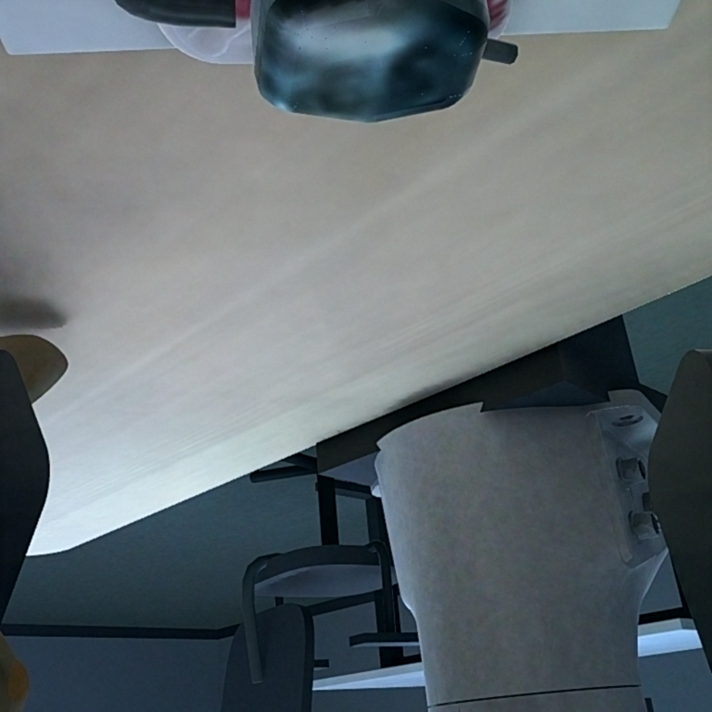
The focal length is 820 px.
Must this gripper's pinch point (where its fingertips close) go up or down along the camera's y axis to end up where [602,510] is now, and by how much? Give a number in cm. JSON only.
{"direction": "down", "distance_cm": 7.1}

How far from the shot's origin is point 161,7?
0.390 ft

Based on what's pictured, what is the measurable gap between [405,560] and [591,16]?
0.347m

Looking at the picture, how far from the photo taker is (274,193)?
273 millimetres

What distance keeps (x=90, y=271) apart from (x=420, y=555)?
0.229 meters

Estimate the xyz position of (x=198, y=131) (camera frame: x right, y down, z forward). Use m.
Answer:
(-0.047, -0.067, 0.243)

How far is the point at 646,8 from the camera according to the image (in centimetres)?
15.6

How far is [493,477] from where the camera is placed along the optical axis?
0.415 m

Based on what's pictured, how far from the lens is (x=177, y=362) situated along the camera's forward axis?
1.258 feet

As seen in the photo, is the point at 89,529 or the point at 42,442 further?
the point at 89,529

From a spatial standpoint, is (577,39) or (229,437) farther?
(229,437)

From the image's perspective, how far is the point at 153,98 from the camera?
0.753 ft

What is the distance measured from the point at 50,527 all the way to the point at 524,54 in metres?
0.531

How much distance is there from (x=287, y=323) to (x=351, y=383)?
0.253 feet

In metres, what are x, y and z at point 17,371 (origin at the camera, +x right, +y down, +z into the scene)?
(-0.036, 0.002, 0.086)

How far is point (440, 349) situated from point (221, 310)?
4.41 inches

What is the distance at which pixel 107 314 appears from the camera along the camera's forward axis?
33.8 centimetres

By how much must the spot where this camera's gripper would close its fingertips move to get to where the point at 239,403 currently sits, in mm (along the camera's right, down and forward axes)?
(-61, 20, 345)

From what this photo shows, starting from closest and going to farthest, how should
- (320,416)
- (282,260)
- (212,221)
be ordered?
1. (212,221)
2. (282,260)
3. (320,416)

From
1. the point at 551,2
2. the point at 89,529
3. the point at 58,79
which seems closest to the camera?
the point at 551,2

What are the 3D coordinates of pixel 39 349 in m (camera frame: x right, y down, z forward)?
(-0.123, -0.003, 0.319)

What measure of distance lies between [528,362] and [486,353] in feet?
0.075

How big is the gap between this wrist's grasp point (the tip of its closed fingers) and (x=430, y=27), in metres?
0.056

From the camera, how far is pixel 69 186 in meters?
0.261

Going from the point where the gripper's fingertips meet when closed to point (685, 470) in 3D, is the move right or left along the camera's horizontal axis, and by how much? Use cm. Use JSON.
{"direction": "right", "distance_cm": 3.5}

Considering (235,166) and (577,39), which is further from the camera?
(235,166)

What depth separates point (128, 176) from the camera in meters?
0.259
